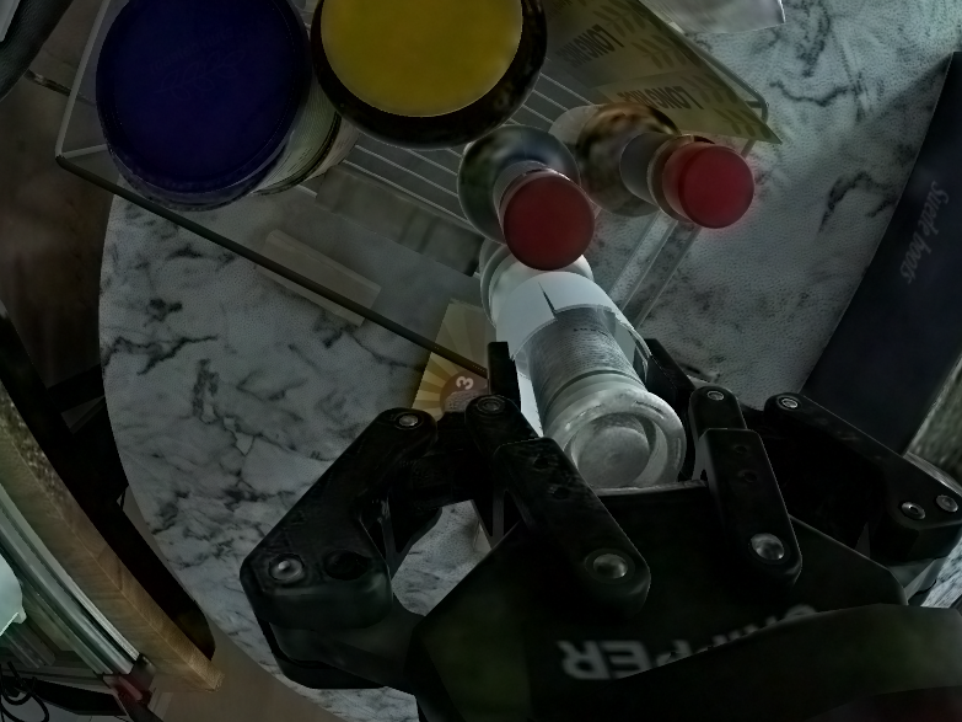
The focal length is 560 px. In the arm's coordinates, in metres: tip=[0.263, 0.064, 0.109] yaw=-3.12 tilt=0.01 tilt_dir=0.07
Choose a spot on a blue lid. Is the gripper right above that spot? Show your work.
Blue lid: pixel (221, 92)
Where the gripper would land: (557, 332)
Gap right in the image: about -0.116 m
Gap up in the image: about 0.092 m
Image right, in the arm's axes = (cos(yaw), sin(yaw)) = (cos(-3.12), sin(-3.12)) = (-1.000, -0.022)
Image up, in the arm's axes = (-sin(yaw), cos(yaw)) = (0.022, -1.000)
Move = gap right * image right + gap up * image up = -0.116 * (-1.000, -0.022) + 0.092 * (0.022, -1.000) = (0.118, -0.089) m
Goal = tip + move = (0.263, 0.064) + (0.118, -0.089) = (0.381, -0.025) m
Distance to move = sqrt(0.118^2 + (-0.089)^2) = 0.148 m
Lined up (within 0.02 m)? 0.148 >= 0.02, so no
